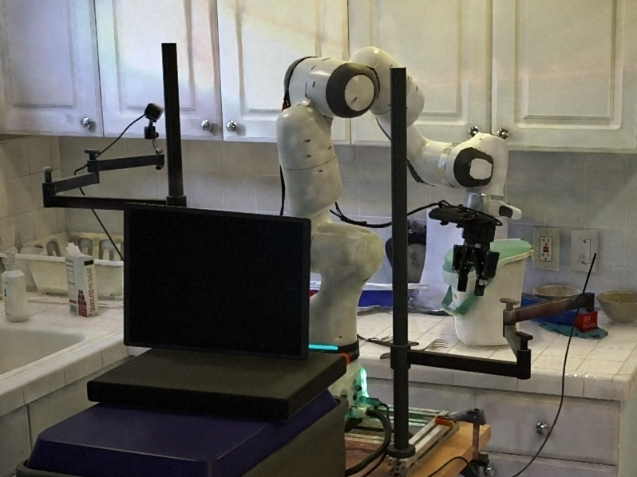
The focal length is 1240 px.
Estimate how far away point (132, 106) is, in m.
3.462
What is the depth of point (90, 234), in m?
3.977
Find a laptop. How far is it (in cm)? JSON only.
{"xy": [249, 299], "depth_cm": 224.6}
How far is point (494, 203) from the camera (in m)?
2.719
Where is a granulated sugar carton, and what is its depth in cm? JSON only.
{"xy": [77, 261], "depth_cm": 343.2}
